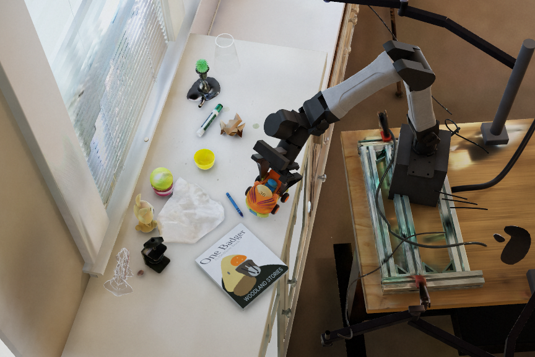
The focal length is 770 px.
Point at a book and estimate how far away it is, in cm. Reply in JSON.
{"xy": [240, 276], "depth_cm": 193.7}
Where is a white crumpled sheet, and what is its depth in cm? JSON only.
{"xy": [197, 214], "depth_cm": 203.7}
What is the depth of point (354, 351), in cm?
282.5
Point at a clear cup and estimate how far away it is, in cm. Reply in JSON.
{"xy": [227, 55], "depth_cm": 225.8}
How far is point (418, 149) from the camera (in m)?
2.110
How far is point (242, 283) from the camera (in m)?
1.926
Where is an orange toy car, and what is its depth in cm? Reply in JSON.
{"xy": [259, 196], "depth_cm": 197.2}
